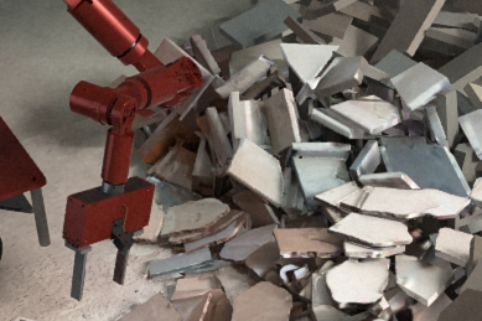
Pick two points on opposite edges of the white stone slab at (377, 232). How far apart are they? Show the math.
Real span ≈ 13.1 cm
Endpoints: (335, 224), (412, 239)
Span in the image = √((412 − 335)² + (239 − 224)²) = 78 px
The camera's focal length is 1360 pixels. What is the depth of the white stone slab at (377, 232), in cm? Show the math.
Depth = focal length × real span ÷ span in the image = 1360 × 13.1 ÷ 78 = 228.4 cm
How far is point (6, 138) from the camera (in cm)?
237.9
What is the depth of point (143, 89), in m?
2.18
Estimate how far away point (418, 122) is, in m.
2.57
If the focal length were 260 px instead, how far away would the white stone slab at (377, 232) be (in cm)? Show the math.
Depth = focal length × real span ÷ span in the image = 260 × 13.1 ÷ 78 = 43.7 cm
